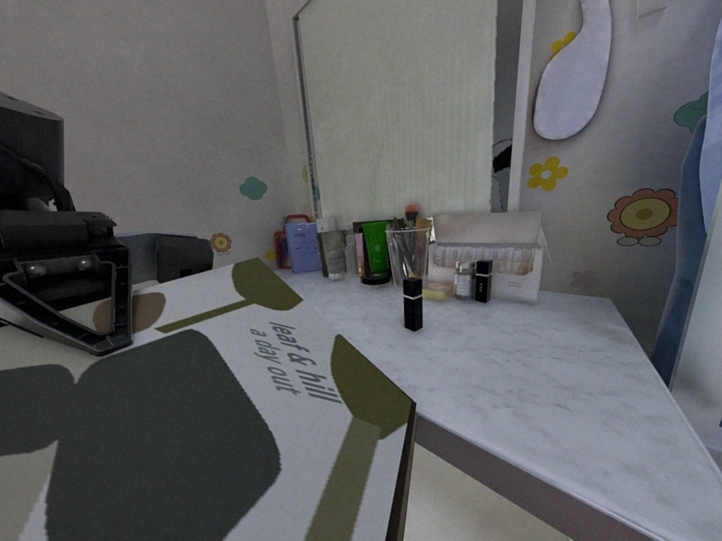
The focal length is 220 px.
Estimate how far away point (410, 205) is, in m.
0.524
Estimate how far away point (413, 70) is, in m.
0.472
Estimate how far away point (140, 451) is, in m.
0.093
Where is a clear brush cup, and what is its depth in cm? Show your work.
Location: (413, 243)
Opposite edges: (390, 260), (427, 254)
Apparent size = √((427 − 390)² + (260 − 254)²) = 37 px
Actual size ≈ 8.2 cm
Depth = focal length × actual size / apparent size = 220 × 8.2 / 37 = 48.8 cm
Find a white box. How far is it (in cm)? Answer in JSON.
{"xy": [527, 234], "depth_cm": 38.7}
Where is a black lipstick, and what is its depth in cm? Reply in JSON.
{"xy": [415, 315], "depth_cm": 31.4}
